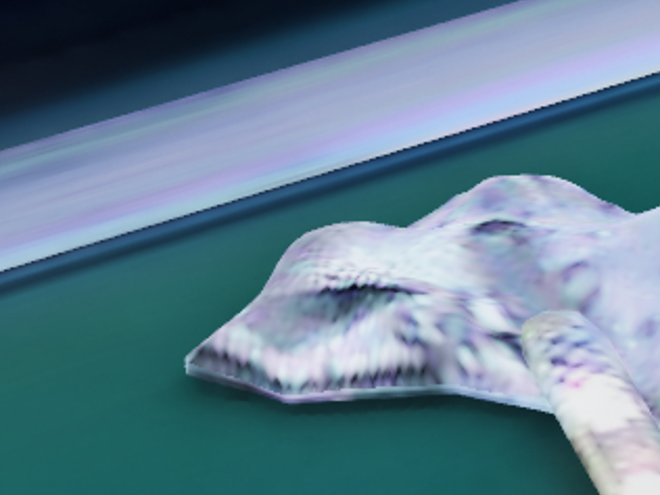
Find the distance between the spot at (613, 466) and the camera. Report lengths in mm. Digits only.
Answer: 331
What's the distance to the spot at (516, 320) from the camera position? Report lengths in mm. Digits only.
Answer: 362
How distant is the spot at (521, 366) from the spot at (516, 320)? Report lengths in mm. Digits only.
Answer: 9
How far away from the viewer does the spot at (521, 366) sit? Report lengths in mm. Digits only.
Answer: 356
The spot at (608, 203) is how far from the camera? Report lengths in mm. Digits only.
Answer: 387
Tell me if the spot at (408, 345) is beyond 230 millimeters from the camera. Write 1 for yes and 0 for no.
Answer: 1
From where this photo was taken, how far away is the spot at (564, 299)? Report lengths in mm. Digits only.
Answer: 365
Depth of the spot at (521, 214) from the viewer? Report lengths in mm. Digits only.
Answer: 380
